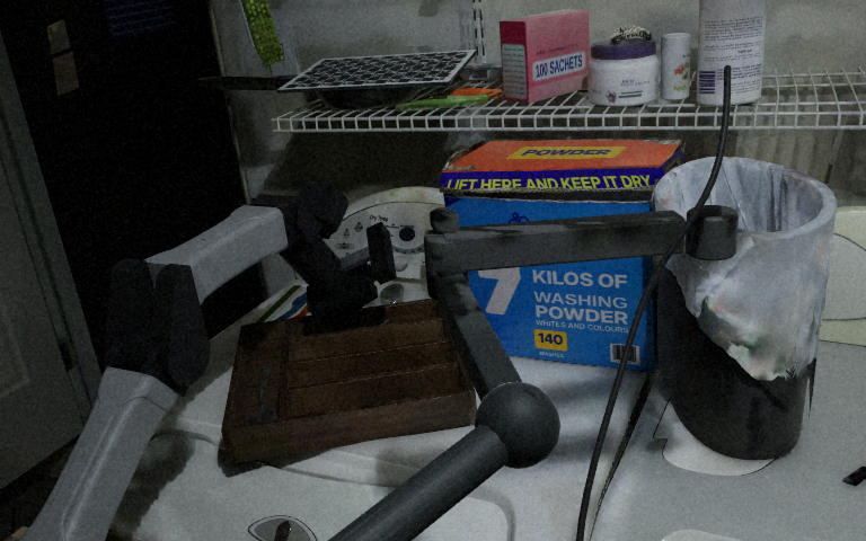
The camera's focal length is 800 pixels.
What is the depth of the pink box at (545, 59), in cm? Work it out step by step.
Real span ≈ 13.2 cm
Edge pixels: (543, 13), (548, 97)
Apparent span = sqrt((548 - 543)^2 + (97 - 13)^2) = 84 px
Depth = focal length * real span / apparent span = 800 * 13.2 / 84 = 125.7 cm
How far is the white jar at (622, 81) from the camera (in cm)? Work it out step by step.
Real span ≈ 10.4 cm
Edge pixels: (587, 83), (658, 79)
Apparent span = sqrt((658 - 587)^2 + (83 - 79)^2) = 71 px
Depth = focal length * real span / apparent span = 800 * 10.4 / 71 = 117.2 cm
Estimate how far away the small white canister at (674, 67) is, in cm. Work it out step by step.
Real span ≈ 9.7 cm
Edge pixels: (674, 100), (676, 32)
Apparent span = sqrt((676 - 674)^2 + (100 - 32)^2) = 68 px
Depth = focal length * real span / apparent span = 800 * 9.7 / 68 = 114.1 cm
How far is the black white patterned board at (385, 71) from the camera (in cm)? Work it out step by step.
Real span ≈ 30.2 cm
Edge pixels: (295, 77), (464, 67)
Apparent span = sqrt((464 - 295)^2 + (77 - 67)^2) = 169 px
Depth = focal length * real span / apparent span = 800 * 30.2 / 169 = 143.0 cm
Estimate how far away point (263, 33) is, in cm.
130.0
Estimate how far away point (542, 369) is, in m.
1.107
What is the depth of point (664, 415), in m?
0.967
